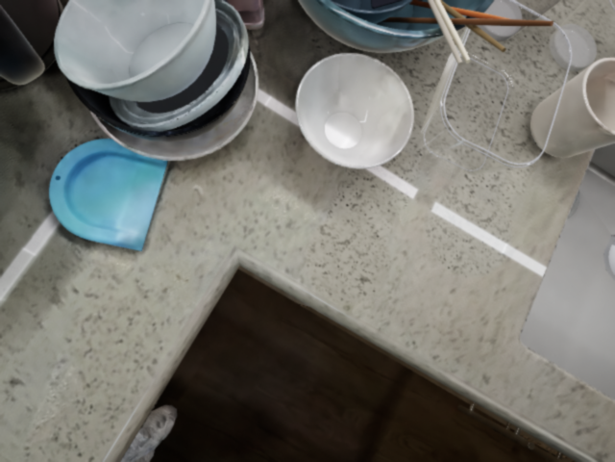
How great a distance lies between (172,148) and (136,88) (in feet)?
0.36

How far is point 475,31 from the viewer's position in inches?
14.06

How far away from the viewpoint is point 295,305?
125.2 cm

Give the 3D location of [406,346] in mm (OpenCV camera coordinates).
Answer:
(114, 131, 429)

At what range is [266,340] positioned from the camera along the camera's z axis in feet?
4.00

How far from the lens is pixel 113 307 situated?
38.3cm

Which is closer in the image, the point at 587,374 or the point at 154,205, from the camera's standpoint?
the point at 154,205

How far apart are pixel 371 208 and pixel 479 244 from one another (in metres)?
0.14

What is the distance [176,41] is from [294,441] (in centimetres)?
118.2

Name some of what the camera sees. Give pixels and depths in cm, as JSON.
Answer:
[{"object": "light blue slab", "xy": [120, 192], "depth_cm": 39.6}, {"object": "white bowl", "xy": [368, 115], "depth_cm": 45.0}]

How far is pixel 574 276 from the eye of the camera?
0.66 metres

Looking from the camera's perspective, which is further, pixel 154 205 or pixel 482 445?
pixel 482 445

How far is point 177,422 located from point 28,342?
2.995ft

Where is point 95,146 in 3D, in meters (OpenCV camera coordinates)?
(-0.222, -0.088, 0.392)

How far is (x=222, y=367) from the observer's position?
46.58 inches

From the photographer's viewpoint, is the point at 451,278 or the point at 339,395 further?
the point at 339,395

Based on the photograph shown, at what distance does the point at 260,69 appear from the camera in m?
0.45

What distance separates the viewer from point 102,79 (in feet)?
1.13
